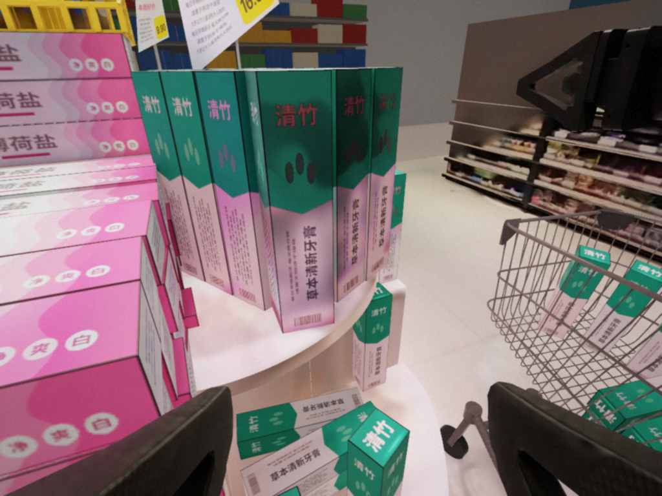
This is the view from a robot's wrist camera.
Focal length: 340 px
1. Range to pixel (220, 390) (cm)? Reply in plain English.
The depth of pixel (220, 390) is 8.1 cm.
2. Camera distance of the pink carton at (70, 51) (cm)? Reply in plain English.
The pink carton at (70, 51) lies at roughly 33.8 cm from the camera.
3. Report the point-to-point distance between pixel (375, 417) and the grey metal shopping cart at (607, 218). I need it in cm. Reply in plain English.
The vector from pixel (375, 417) to the grey metal shopping cart at (607, 218) has a length of 74.1 cm.
4. Which is farther out, the grey metal shopping cart at (607, 218) or pixel (344, 393)? Reply in plain English.
Between the grey metal shopping cart at (607, 218) and pixel (344, 393), the object deeper in the scene is the grey metal shopping cart at (607, 218).
5. Estimate depth: pixel (55, 190). I need it in cm. Reply in plain English.
Pixel (55, 190) lies at roughly 28.7 cm from the camera.
6. How far away does pixel (64, 49) sit from the point where this was shot (cm)? Reply in plain English.
The camera sees pixel (64, 49) at a depth of 33.6 cm.
7. How far are pixel (220, 390) and the pink carton at (70, 51) from each other (cm)? Reply in plain English.
The estimated distance from the pink carton at (70, 51) to pixel (220, 390) is 41.3 cm.
8. Of the two, pixel (143, 117) and pixel (617, 324), which one is farther back? Reply in plain English.
In terms of distance to the camera, between pixel (143, 117) and pixel (617, 324) the larger belongs to pixel (617, 324).
